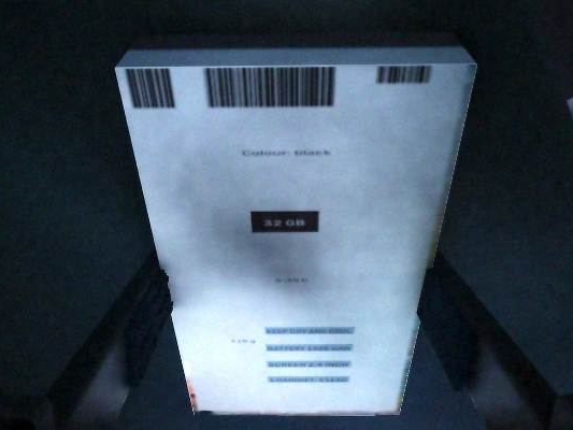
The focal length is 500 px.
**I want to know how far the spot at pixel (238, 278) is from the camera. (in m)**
0.164

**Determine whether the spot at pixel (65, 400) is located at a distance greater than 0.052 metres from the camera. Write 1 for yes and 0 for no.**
1

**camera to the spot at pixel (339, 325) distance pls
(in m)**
0.178

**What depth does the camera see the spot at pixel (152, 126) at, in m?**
0.131

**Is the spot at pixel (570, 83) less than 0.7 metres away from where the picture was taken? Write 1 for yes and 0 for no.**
1

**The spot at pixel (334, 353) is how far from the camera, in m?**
0.188

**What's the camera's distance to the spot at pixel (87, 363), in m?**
0.112

